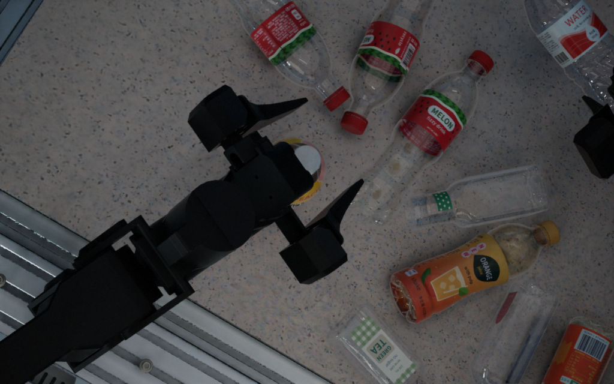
Operator: how far away is the clear plastic bottle at column 507, row 347 from the camera in this shot
(A) 0.54 m
(B) 1.38 m
(C) 0.87 m
Robot: B
Operator: Between the clear plastic bottle at column 507, row 347 and the point at column 589, row 314, how far is it?
(A) 0.14 m
(B) 0.25 m
Robot: A
Operator: I need to know if the point at column 205, row 222 is closer than 0.4 m to the camera.
(A) No
(B) Yes
Robot: A
